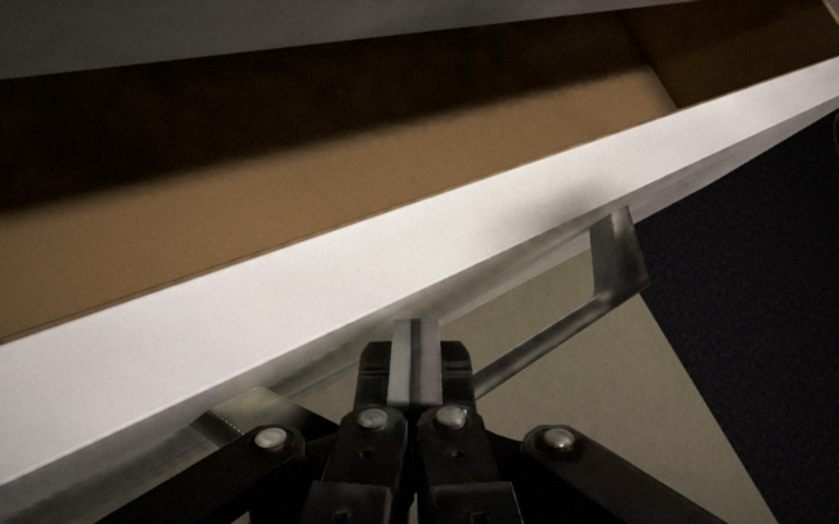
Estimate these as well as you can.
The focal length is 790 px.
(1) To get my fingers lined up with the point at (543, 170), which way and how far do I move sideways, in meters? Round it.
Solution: right 0.03
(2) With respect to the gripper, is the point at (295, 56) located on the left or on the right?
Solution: left
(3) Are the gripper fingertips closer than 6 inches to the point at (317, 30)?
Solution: yep
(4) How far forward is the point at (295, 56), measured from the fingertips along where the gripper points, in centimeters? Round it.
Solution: 25
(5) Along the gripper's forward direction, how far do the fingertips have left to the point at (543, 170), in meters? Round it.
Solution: 0.03
